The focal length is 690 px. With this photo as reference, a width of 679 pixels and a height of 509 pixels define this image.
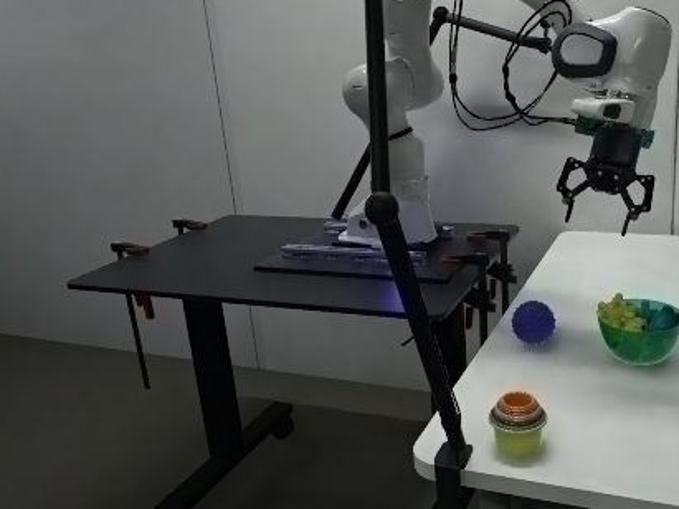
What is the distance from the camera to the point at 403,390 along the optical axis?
2.429 metres

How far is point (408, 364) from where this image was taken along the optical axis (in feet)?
7.893

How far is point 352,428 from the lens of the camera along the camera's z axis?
2237 mm

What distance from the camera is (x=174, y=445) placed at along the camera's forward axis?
229.0 cm

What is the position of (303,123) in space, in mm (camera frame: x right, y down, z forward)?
(-105, -435, 2315)

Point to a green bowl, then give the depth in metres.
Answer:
(655, 347), 1.107 metres

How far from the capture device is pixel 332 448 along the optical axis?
214.4 centimetres

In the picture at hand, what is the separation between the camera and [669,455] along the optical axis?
0.908 m

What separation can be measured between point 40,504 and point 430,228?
1398mm

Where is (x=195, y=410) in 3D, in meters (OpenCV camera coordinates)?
(-0.476, 0.541, 2.490)

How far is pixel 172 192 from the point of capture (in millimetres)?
2678

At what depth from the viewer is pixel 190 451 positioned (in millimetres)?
2239
